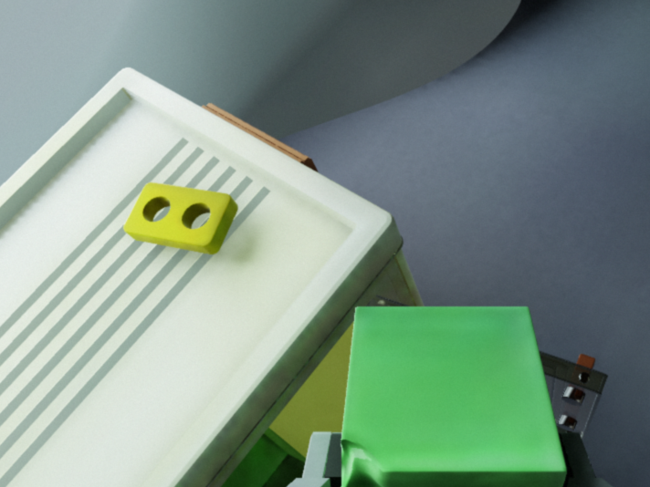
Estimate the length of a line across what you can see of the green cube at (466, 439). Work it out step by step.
Physical size ≈ 4.7 cm
Edges: (341, 439), (559, 439)
Size in the image = 559 - 341 = 218 px
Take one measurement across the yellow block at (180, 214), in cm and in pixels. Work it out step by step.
Physical size ≈ 2.7 cm
Edges: (175, 247), (186, 187)
Size in the image = sqrt((186 - 175)^2 + (247 - 187)^2) = 61 px
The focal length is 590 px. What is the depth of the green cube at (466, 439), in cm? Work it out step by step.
Depth = focal length * physical size / size in the image = 590 * 4.7 / 218 = 12.7 cm
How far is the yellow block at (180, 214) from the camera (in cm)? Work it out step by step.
Depth = focal length * physical size / size in the image = 590 * 2.7 / 61 = 26.1 cm
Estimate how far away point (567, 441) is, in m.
0.145
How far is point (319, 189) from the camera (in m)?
0.249
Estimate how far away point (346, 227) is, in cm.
24.9
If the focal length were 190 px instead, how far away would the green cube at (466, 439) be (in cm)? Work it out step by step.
Depth = focal length * physical size / size in the image = 190 * 4.7 / 218 = 4.1 cm
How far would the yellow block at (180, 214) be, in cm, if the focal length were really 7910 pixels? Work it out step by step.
Depth = focal length * physical size / size in the image = 7910 * 2.7 / 61 = 350.1 cm
